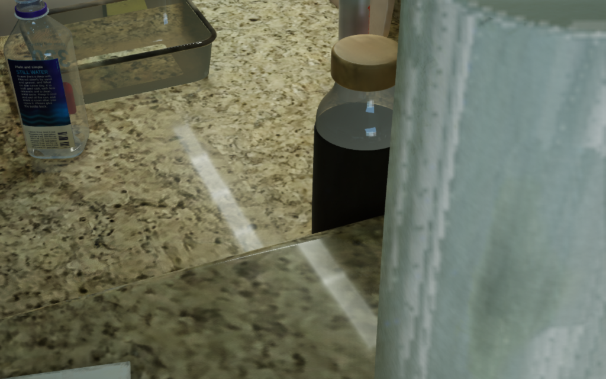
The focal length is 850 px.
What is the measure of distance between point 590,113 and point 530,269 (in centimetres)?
6.9

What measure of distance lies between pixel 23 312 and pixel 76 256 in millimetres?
219

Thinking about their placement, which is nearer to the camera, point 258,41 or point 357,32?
point 357,32

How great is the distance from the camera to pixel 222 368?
0.519 meters

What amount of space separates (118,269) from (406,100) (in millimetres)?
494

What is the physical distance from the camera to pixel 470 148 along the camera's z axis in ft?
0.985

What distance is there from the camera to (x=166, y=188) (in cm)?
86.0

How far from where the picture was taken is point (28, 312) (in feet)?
1.837

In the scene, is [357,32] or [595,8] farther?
[357,32]

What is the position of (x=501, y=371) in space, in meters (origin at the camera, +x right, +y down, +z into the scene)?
(0.082, 0.075, 0.351)

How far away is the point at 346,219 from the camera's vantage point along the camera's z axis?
26.26 inches

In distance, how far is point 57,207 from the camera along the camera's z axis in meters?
0.836

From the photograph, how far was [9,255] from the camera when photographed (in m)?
0.779

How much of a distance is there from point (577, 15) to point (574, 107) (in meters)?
0.029

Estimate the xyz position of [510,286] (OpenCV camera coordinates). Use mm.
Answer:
(79, 37, 324)

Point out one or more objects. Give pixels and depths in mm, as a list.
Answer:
- clear plastic bottle (43,125): 872 mm

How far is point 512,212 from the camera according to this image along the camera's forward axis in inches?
11.98
